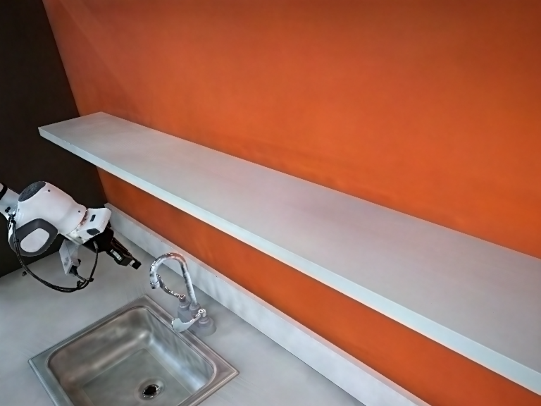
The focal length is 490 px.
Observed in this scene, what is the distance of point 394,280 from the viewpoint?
61.1cm

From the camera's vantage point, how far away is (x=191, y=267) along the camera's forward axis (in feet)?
4.868

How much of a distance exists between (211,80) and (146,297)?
761 mm

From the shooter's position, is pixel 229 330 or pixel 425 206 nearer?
pixel 425 206

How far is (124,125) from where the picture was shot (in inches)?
54.90

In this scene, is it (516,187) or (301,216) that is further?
(301,216)

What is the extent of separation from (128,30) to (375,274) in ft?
3.051

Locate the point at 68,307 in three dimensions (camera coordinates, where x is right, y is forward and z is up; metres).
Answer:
(-0.625, 1.506, -0.324)

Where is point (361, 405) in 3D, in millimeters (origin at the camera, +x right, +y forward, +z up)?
(196, 1050, -437)

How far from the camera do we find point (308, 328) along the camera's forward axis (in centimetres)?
113.4

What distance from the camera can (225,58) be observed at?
0.960 metres

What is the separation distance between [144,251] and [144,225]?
0.348 feet

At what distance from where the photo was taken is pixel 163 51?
1131mm

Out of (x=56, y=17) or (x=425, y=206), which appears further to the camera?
(x=56, y=17)

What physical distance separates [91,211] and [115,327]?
0.407 meters

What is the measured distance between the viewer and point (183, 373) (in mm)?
1341

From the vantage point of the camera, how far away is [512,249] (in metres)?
0.649
